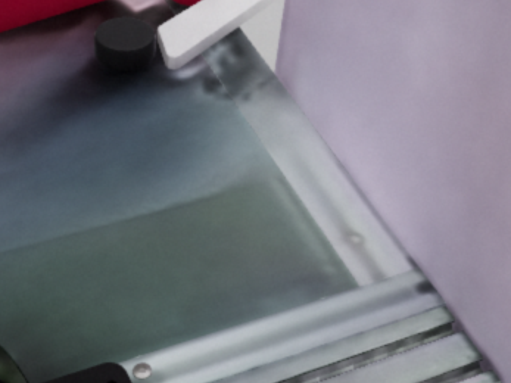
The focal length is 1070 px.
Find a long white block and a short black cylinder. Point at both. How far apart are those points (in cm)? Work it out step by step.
Long white block: pixel (202, 15), depth ≈ 83.8 cm
Short black cylinder: pixel (133, 37), depth ≈ 79.2 cm
Offset in the image plane ≈ 5.2 cm
Depth offset = 83.8 − 79.2 = 4.6 cm
Total distance = √(offset in the image plane² + depth offset²) = √(5.2² + 4.6²) = 6.9 cm
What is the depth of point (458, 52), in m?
0.58
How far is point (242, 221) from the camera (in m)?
0.68
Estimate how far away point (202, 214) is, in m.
0.68
